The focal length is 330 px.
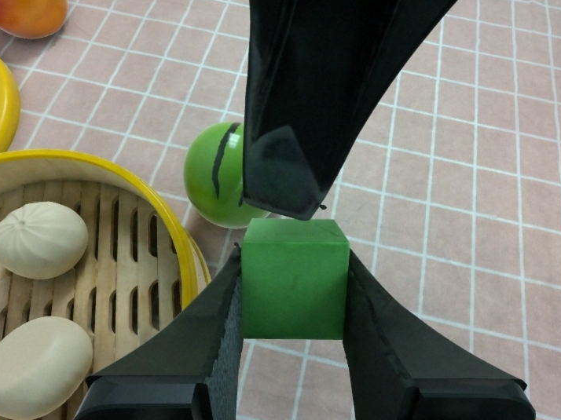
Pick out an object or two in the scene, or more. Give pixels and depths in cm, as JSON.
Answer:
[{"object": "white bun", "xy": [27, 360], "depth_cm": 17.1}, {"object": "green cube", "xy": [308, 276], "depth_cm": 10.7}]

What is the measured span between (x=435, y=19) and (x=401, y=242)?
223mm

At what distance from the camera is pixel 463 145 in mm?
311

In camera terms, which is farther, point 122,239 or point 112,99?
point 112,99

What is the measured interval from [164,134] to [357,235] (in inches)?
7.61

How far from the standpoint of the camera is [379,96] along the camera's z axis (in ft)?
0.266

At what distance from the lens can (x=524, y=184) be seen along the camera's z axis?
29.7 cm

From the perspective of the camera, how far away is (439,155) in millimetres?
305

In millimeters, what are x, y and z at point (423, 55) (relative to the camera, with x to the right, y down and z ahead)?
(150, -162, 351)

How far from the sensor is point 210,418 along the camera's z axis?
63 mm

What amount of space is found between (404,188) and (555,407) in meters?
0.187

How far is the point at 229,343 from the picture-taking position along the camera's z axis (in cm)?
8.5

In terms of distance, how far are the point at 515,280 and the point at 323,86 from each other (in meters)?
0.265

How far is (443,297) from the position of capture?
258 mm

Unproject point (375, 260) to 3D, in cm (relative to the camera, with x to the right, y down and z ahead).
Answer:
(7.6, 4.0, 26.7)

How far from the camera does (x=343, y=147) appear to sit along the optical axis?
0.289ft

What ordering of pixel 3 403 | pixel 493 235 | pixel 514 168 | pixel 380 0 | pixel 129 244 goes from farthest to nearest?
1. pixel 514 168
2. pixel 493 235
3. pixel 129 244
4. pixel 3 403
5. pixel 380 0

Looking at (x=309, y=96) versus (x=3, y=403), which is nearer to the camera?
(x=309, y=96)
